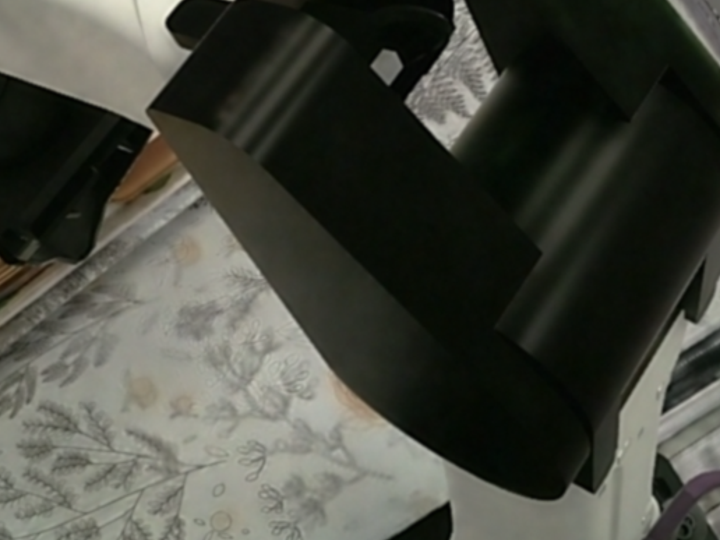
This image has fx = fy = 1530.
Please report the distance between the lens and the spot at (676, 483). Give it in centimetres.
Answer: Roughly 70.3 cm.
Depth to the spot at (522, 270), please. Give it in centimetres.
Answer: Roughly 29.8 cm.
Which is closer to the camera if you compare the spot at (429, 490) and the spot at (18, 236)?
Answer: The spot at (18, 236).
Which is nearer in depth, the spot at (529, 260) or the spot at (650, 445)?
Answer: The spot at (529, 260).
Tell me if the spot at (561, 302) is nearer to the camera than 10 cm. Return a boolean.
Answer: False
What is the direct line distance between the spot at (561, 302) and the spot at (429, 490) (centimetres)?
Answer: Roughly 40.0 cm.
